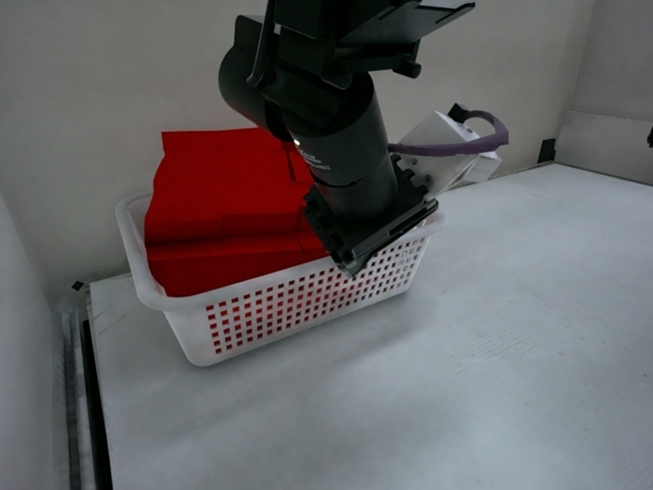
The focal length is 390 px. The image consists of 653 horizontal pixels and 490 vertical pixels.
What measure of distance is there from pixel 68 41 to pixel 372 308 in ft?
1.522

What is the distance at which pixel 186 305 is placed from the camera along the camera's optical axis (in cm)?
30.9

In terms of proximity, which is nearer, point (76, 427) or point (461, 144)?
point (461, 144)

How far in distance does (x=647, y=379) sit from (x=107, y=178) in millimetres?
655

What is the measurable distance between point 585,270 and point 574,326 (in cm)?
14.9

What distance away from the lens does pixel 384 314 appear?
1.547ft

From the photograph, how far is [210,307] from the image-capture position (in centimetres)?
42.3

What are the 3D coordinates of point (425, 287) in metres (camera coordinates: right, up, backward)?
(0.132, -0.057, -0.522)

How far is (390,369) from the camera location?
0.393 metres

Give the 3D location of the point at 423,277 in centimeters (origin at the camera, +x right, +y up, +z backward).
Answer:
(13.6, -4.5, -54.5)

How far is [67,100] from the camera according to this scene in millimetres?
459

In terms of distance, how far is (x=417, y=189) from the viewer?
302 millimetres

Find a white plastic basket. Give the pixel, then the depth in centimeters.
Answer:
[191, 318], 33.5 centimeters

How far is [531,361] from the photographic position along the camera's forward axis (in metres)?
0.401

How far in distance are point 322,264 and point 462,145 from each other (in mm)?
161

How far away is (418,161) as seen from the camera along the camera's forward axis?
1.018 ft

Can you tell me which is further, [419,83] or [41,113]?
[419,83]

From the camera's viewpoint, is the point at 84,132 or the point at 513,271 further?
the point at 513,271
